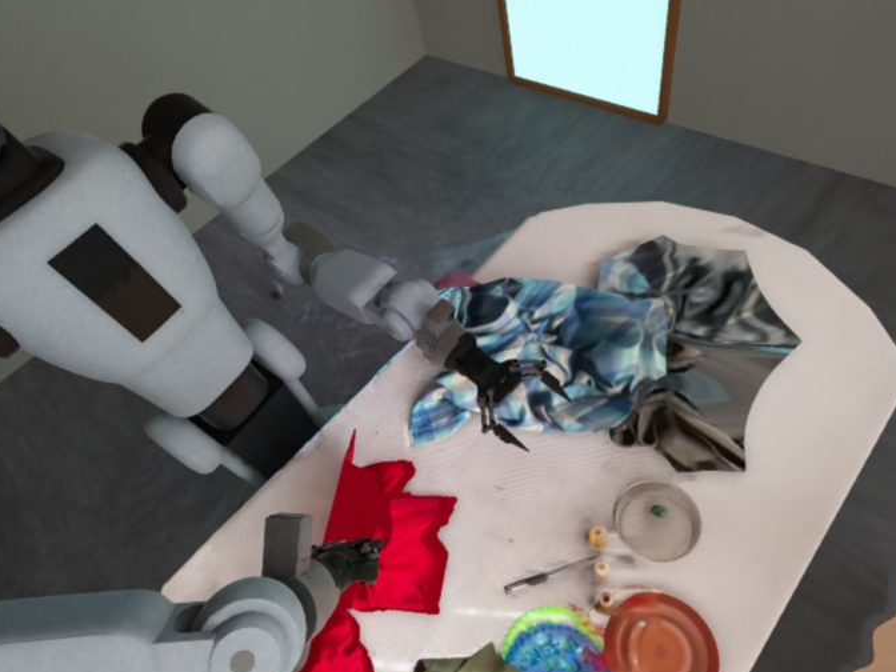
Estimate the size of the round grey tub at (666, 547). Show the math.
True size ≈ 12.3 cm
Edges: (613, 521), (701, 521)
Apparent size = 701 - 613 = 88 px
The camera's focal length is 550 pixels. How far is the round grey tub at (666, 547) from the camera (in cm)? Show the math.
Depth = focal length * true size / apparent size = 550 * 12.3 / 88 = 76.9 cm
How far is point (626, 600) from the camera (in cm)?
76.5
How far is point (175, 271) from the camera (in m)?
0.73
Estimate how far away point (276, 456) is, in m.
1.12
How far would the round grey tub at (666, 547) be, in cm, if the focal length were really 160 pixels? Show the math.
Depth = focal length * true size / apparent size = 160 * 12.3 / 88 = 22.4 cm
